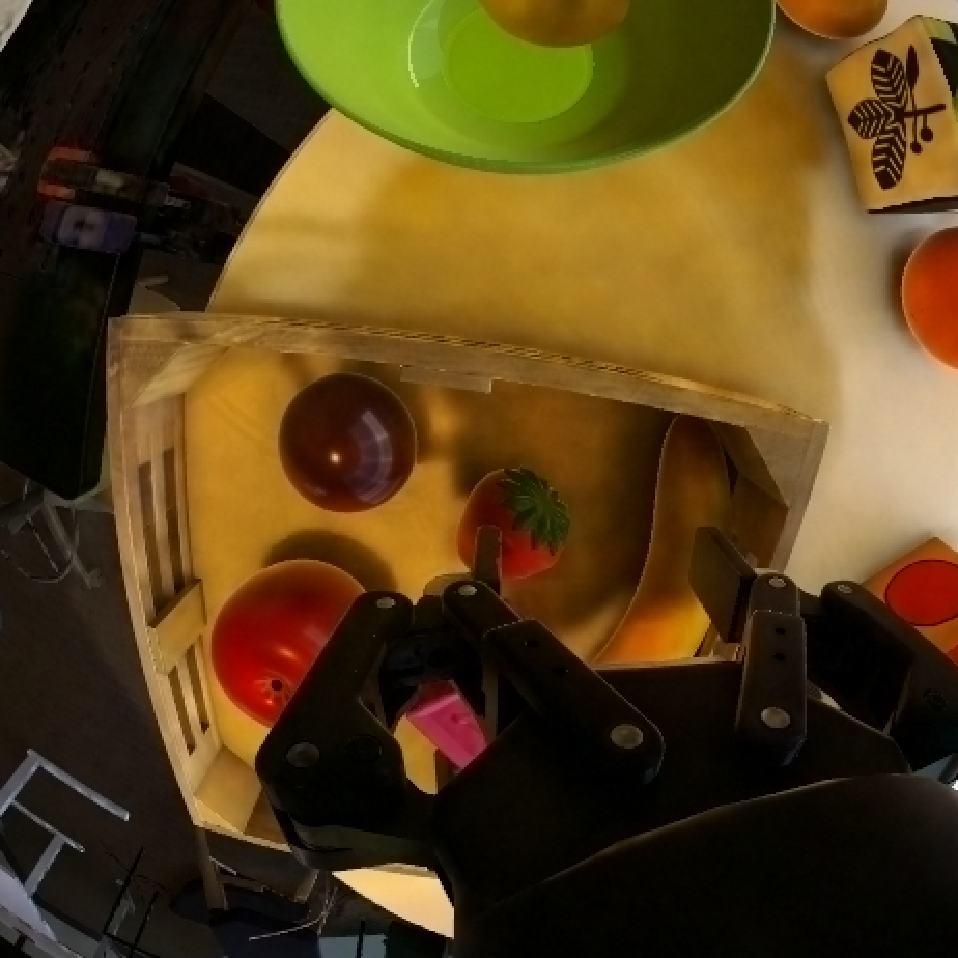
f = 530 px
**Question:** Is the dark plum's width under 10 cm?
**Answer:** yes

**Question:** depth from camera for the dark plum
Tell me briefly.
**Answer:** Approximately 17.9 cm.

